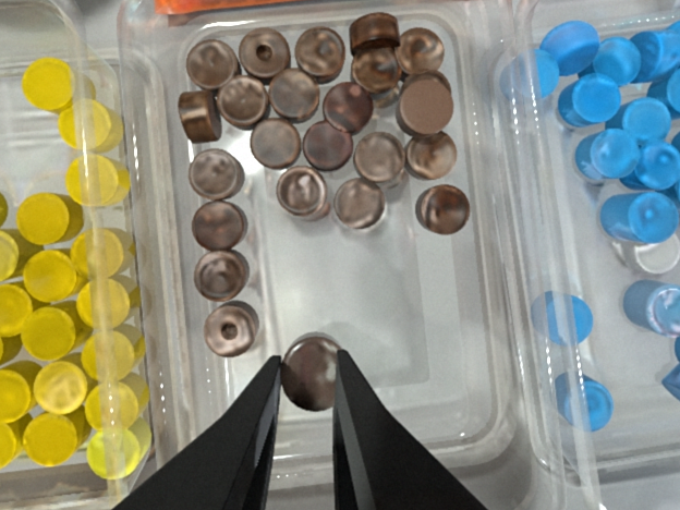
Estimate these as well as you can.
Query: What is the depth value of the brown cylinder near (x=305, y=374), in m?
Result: Approximately 0.106 metres
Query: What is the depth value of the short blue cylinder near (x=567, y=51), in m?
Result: Approximately 0.125 metres
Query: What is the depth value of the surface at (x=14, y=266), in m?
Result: Approximately 0.124 metres
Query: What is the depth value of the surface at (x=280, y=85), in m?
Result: Approximately 0.124 metres
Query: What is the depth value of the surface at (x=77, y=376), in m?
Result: Approximately 0.134 metres
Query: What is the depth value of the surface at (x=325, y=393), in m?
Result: Approximately 0.106 metres
